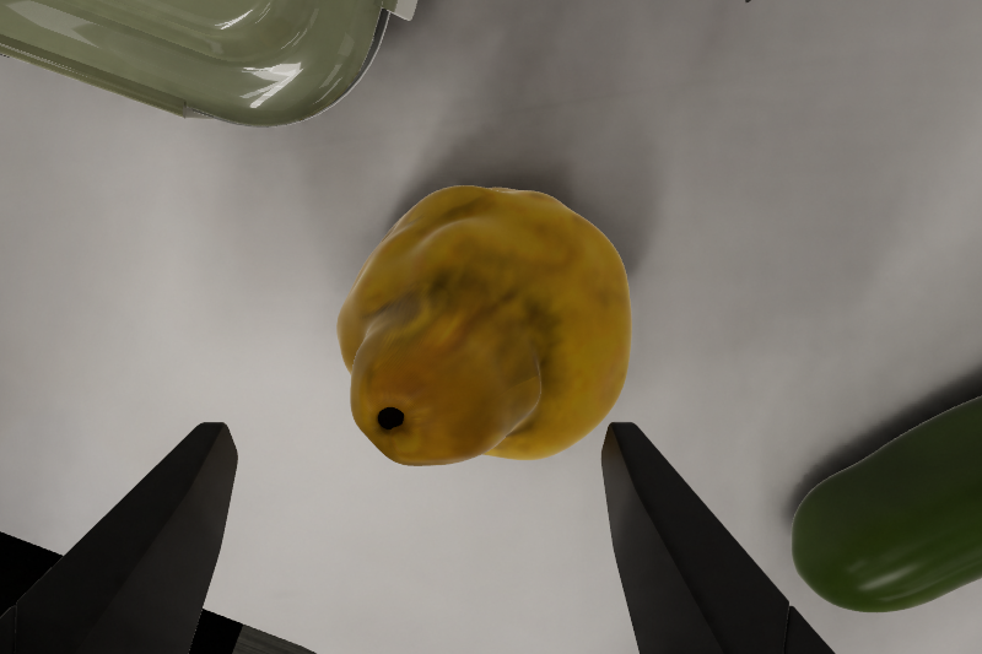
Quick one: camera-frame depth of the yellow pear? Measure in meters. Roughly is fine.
0.10 m
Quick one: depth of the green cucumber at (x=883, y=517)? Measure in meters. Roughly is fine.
0.17 m
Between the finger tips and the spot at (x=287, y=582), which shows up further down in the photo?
The spot at (x=287, y=582)
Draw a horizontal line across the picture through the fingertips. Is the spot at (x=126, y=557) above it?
No
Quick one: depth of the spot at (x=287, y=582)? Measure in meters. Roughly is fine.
0.22 m
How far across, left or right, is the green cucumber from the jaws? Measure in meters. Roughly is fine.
0.13 m to the right
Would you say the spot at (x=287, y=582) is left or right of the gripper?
Left
